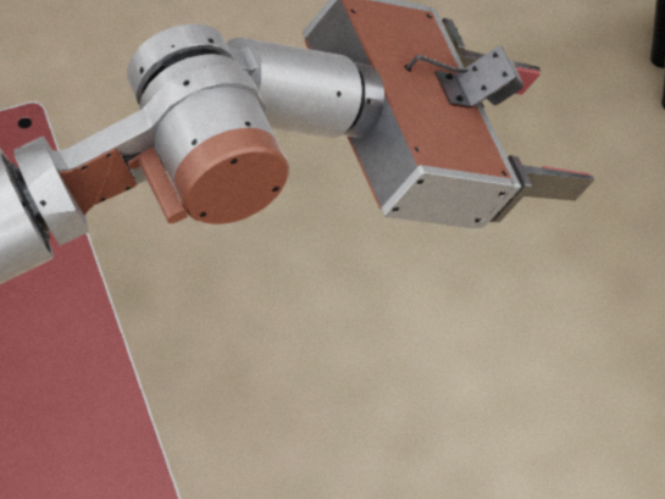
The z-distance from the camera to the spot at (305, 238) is 298 centimetres.
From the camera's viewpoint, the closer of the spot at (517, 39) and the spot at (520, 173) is the spot at (520, 173).
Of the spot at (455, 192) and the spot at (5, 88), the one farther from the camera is the spot at (5, 88).
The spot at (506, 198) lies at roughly 193 centimetres from the camera.
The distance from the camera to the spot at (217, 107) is 178 centimetres.
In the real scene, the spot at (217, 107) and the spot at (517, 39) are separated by 136 centimetres, point to point.
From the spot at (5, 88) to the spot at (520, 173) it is 123 centimetres.
